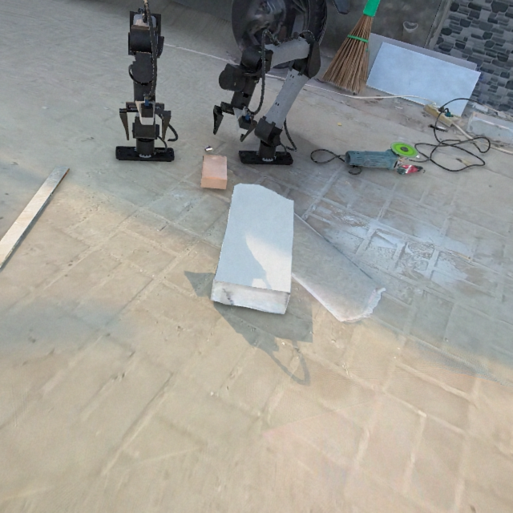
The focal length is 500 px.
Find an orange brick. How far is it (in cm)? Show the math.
Position in the image: (218, 173)
Endpoints: (201, 170), (226, 172)
Span in the image = sqrt((226 - 201)^2 + (172 - 170)^2) = 25 px
True span: about 8.3 cm
Depth = focal length * true span / span in the image = 500 * 8.3 / 25 = 166.0 cm
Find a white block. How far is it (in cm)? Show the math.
Position in the image: (248, 270)
Endpoints: (222, 240), (292, 253)
Span in the image = sqrt((292 - 222)^2 + (253 - 240)^2) = 71 px
True span: about 19.4 cm
Depth = focal length * true span / span in the image = 500 * 19.4 / 71 = 136.6 cm
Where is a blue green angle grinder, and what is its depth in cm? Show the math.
Position in the image: (356, 158)
Endpoints: (349, 164), (417, 151)
Span in the image = sqrt((417 - 349)^2 + (164 - 151)^2) = 69 px
True span: about 27.3 cm
Depth = focal length * true span / span in the image = 500 * 27.3 / 69 = 197.8 cm
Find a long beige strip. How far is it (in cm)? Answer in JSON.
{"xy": [10, 244], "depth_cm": 132.7}
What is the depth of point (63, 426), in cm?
100.1
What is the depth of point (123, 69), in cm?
223.0
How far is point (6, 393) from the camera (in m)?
1.033
